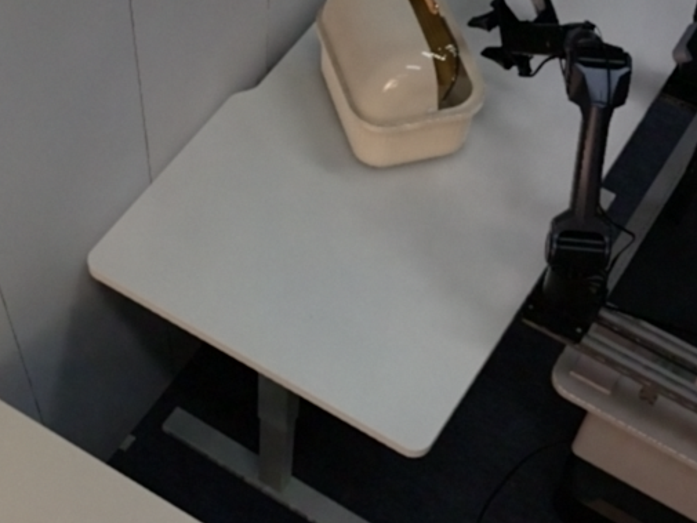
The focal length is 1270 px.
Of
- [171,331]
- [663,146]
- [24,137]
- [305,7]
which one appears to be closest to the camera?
[24,137]

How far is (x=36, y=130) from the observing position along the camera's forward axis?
1917 mm

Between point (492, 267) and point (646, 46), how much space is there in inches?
26.31

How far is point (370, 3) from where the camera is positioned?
2323 mm

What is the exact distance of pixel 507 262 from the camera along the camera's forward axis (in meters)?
2.315

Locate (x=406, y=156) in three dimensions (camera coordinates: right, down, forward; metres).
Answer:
(0.109, -0.197, 2.411)

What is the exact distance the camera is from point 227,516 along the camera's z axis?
2.792 metres

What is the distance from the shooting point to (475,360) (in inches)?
86.27

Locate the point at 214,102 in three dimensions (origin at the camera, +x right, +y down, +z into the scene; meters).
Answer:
(-0.259, -0.307, 2.457)

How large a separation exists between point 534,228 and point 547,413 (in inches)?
30.34

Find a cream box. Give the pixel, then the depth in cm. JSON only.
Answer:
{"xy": [421, 105], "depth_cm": 229.8}

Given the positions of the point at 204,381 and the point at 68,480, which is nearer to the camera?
the point at 68,480

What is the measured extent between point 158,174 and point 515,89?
0.735 meters

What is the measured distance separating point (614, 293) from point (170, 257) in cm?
78.6

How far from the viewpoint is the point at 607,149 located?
8.159 ft

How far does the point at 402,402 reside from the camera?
2.134 metres

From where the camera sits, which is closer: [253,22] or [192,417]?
[253,22]

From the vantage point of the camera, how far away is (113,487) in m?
2.006
